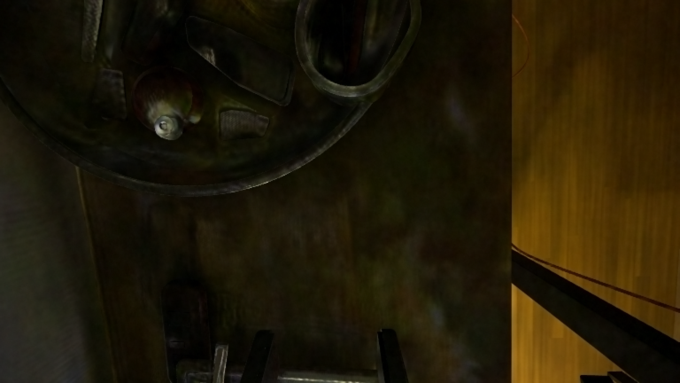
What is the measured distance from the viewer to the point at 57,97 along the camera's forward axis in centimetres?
16.8

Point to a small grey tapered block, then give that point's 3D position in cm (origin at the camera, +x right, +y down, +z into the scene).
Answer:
(251, 122), at (-6.3, -4.9, 17.7)

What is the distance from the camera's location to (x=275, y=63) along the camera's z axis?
0.162 meters

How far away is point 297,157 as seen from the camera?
0.150m

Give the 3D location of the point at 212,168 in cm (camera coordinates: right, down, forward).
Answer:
(-8.7, -1.5, 16.9)

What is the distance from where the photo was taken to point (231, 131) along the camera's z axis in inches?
7.00

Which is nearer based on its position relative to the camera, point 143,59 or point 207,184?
point 207,184

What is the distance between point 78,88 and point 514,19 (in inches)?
44.99

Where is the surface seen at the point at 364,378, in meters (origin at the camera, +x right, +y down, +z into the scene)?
(0.018, 0.136, 0.181)

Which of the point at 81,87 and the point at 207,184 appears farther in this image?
the point at 81,87

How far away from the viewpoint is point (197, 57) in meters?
0.183

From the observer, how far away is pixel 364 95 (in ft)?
0.450

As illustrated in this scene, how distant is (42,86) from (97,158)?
65 millimetres

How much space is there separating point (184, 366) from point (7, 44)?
249 millimetres

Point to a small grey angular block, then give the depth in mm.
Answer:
[105, 100], 172 mm

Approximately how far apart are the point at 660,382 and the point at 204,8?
0.684 meters

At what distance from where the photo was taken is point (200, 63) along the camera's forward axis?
183mm

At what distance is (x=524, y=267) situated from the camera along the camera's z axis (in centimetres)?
61.6
